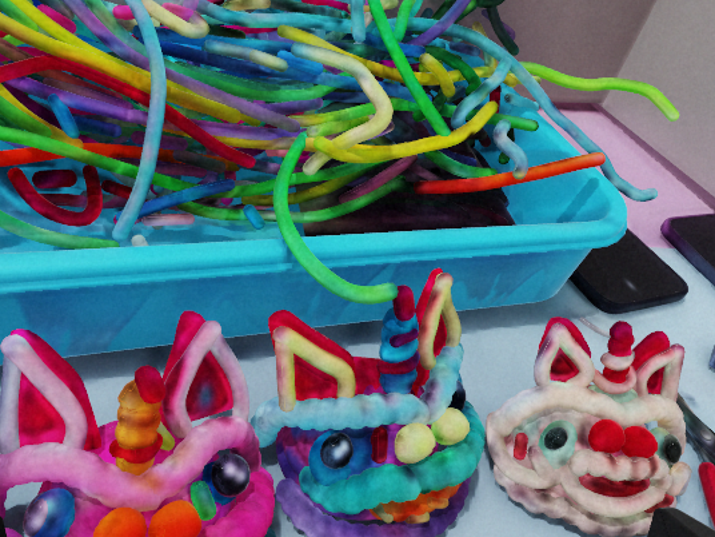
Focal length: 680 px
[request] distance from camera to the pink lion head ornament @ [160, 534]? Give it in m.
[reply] 0.204
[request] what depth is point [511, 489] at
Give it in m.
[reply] 0.298
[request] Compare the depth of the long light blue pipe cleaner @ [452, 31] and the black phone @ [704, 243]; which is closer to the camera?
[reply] long light blue pipe cleaner
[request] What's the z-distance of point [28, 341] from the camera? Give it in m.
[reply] 0.221
